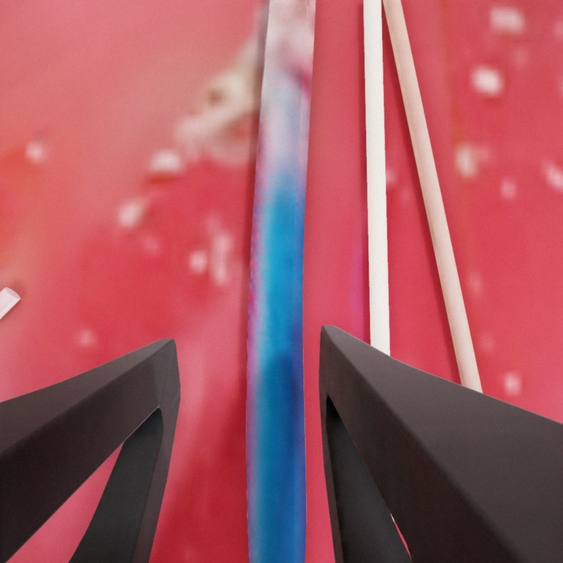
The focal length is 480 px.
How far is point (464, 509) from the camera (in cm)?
2.7
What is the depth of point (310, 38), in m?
0.121
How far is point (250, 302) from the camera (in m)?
0.115
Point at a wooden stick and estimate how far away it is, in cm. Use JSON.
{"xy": [405, 61], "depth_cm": 12.4}
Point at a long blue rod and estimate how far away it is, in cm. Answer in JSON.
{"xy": [290, 78], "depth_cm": 11.9}
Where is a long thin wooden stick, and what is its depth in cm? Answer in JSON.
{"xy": [374, 211], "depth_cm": 12.0}
